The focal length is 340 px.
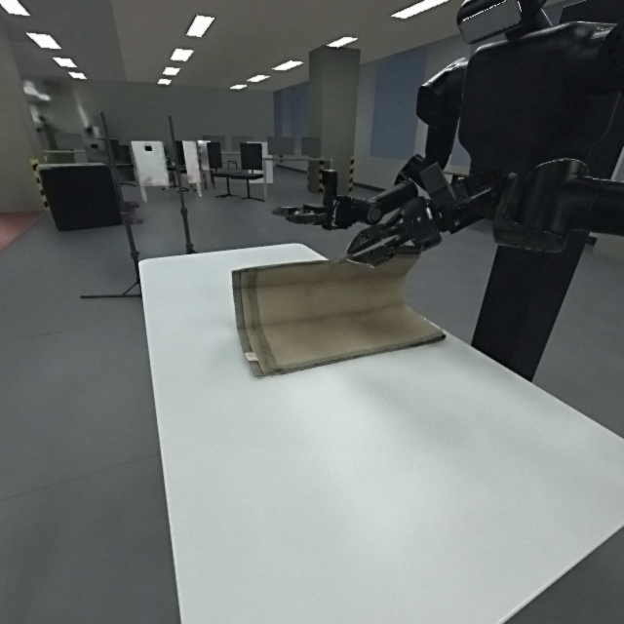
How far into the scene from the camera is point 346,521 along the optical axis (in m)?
0.376

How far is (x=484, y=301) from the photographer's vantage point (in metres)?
1.108

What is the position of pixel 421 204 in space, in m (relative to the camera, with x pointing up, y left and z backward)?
(0.189, -0.192, -0.599)

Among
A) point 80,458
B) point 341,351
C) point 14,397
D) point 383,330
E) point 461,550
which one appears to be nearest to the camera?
point 461,550

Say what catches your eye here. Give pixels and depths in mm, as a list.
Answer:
- brown towel (341, 314): 805 mm

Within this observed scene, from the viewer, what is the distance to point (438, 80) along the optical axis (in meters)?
0.875

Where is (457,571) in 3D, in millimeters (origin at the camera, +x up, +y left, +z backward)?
(-254, -142, -334)

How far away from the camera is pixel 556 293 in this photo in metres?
1.012

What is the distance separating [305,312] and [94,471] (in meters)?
1.175

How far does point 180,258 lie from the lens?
3.847ft

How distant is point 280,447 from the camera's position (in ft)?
1.526

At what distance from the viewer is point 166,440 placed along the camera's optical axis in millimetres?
471

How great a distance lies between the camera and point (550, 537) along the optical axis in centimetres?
36.5

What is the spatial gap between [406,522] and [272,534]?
0.146 m

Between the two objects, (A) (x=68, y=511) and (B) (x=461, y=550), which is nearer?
(B) (x=461, y=550)

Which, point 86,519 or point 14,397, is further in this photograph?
point 14,397

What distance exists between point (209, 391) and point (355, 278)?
408 mm

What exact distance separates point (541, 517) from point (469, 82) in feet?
2.829
